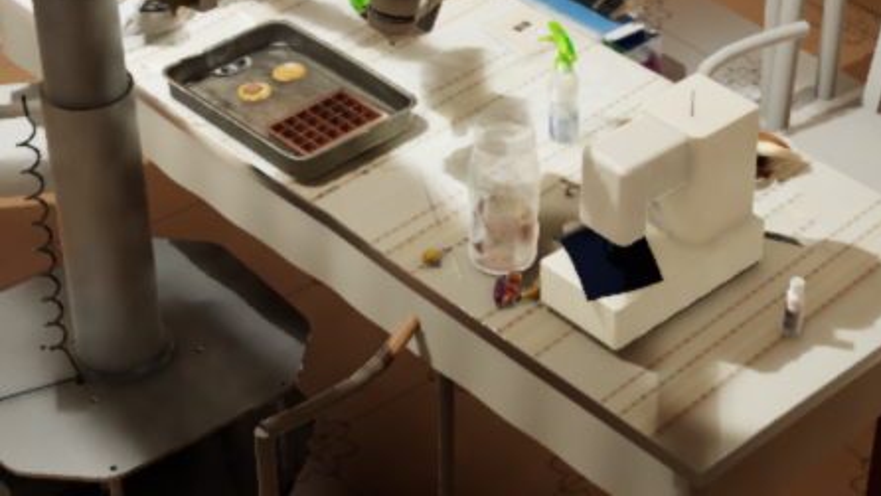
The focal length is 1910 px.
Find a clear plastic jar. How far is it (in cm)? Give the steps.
Location: (502, 240)
Edge pixels: (503, 108), (503, 274)
Span in the image = 274 - 108 = 166 px
Physical span: about 27.1 cm
Depth = focal length * physical span / span in the image = 1910 * 27.1 / 166 = 311.8 cm
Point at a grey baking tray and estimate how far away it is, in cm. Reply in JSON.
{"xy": [220, 74], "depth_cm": 359.7}
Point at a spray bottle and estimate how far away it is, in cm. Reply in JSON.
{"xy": [569, 93], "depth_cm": 335.9}
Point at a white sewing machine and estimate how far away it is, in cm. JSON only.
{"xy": [696, 190], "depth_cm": 296.4}
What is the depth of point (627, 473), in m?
2.863
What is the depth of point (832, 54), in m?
4.840
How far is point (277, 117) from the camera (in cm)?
347.6
